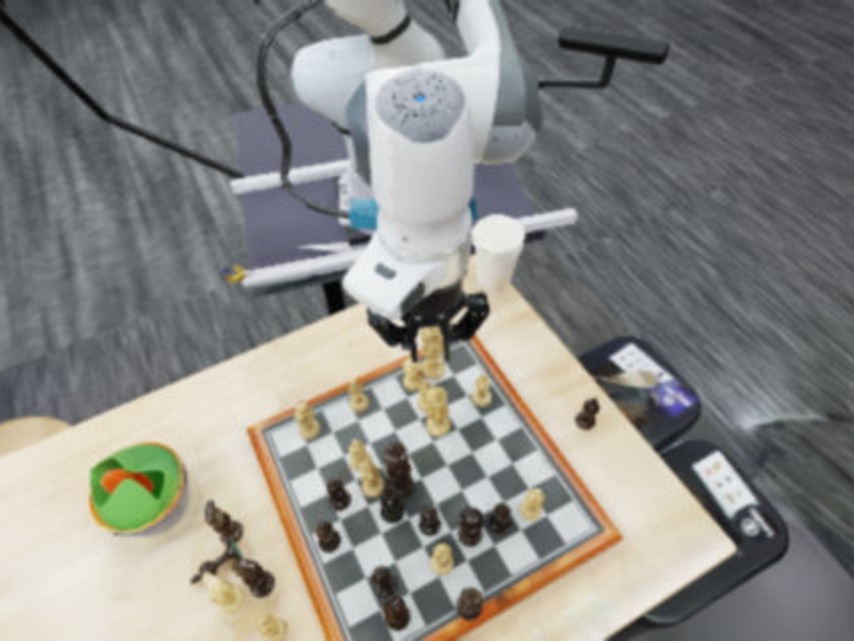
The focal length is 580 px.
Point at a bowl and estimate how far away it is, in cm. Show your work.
Position in the image: (123, 509)
Opposite edges: (94, 506), (177, 464)
Apparent size = sqrt((177 - 94)^2 + (506 - 464)^2) = 93 px
Physical size: about 11.4 cm
Depth = focal length * physical size / apparent size = 580 * 11.4 / 93 = 71.1 cm
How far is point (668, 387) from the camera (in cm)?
139.2
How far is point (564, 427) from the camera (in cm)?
84.0
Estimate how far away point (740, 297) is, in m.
2.206
